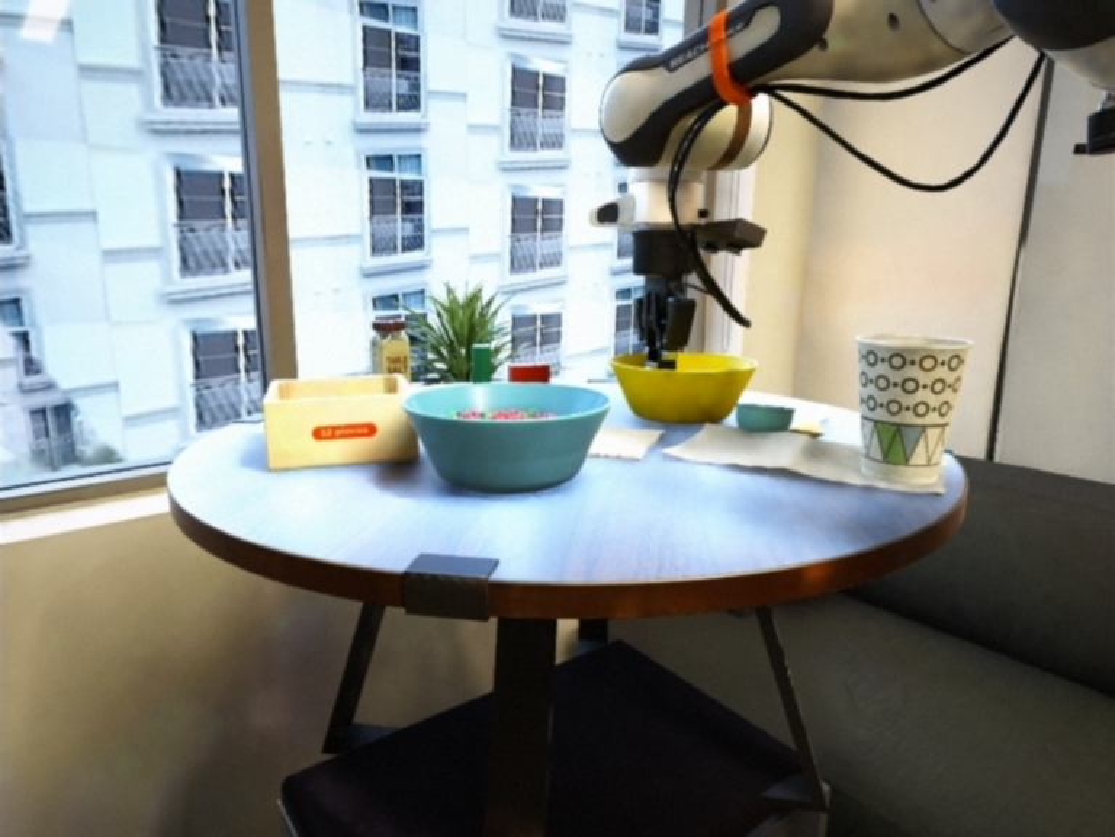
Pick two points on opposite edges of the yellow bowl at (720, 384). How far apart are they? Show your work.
Real span ≈ 14.3 cm
Edge pixels: (620, 387), (745, 387)
Span in pixels = 745 - 620 = 125 px
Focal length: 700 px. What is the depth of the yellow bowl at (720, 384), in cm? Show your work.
Distance from the camera = focal length * real span / span in pixels = 700 * 14.3 / 125 = 80.1 cm
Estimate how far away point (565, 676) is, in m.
1.020
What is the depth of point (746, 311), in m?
2.022
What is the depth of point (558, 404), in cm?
65.5
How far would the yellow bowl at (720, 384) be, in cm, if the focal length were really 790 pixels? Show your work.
Distance from the camera = focal length * real span / span in pixels = 790 * 14.3 / 125 = 90.4 cm
